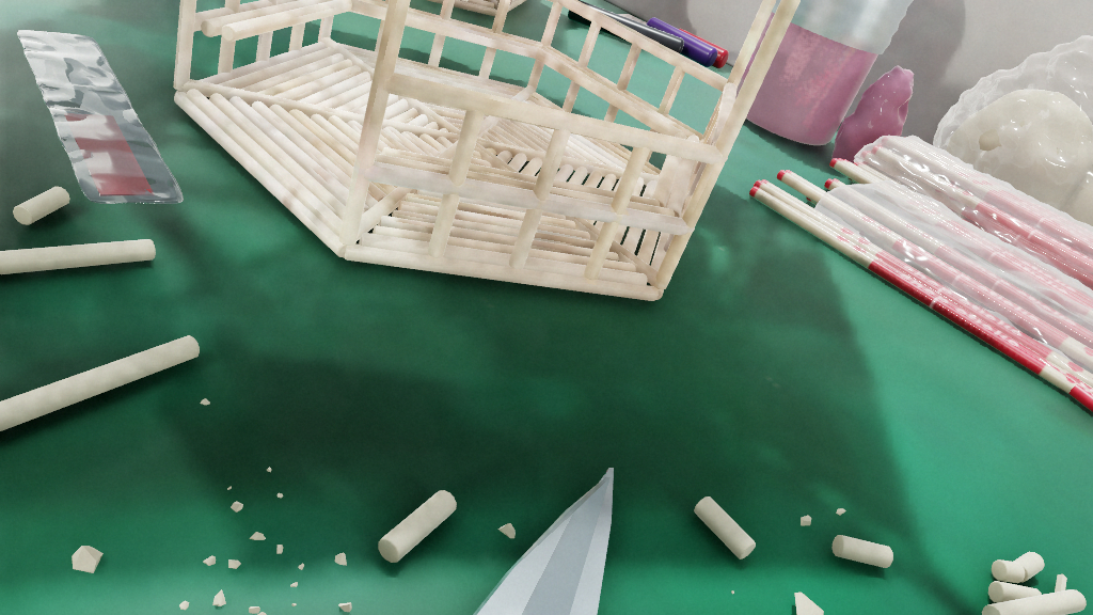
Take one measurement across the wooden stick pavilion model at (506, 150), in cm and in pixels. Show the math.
Physical span ≈ 13.9 cm
Edges: (225, 150), (731, 150)
Apparent span = 731 - 225 = 506 px
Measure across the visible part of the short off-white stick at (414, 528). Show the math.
Physical span ≈ 1.6 cm
Edges: (382, 556), (453, 496)
Apparent span = √((453 - 382)² + (556 - 496)²) = 93 px
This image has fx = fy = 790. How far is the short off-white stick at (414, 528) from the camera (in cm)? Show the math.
Distance = focal length · physical span / apparent span = 790 · 1.6 / 93 = 13.6 cm
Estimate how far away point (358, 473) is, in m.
0.143
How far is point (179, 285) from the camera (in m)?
0.171
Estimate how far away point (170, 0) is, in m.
0.320
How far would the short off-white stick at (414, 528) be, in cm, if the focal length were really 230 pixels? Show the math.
Distance = focal length · physical span / apparent span = 230 · 1.6 / 93 = 4.0 cm
